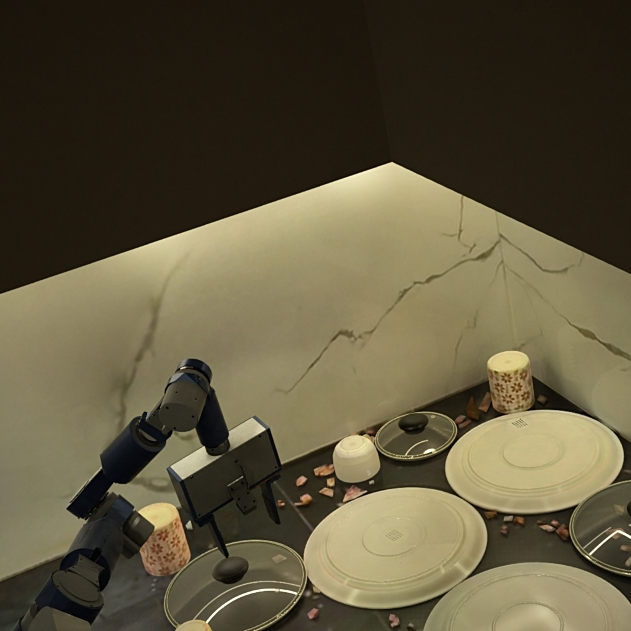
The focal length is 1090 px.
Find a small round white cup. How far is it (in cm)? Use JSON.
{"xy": [358, 453], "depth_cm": 195.7}
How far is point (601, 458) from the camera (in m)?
1.86
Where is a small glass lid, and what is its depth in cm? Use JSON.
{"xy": [408, 434], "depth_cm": 203.0}
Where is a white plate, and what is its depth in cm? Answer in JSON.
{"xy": [415, 543], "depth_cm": 175.3}
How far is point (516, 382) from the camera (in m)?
2.03
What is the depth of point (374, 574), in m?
1.71
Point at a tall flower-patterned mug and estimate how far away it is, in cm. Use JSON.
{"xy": [509, 390], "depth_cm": 204.1}
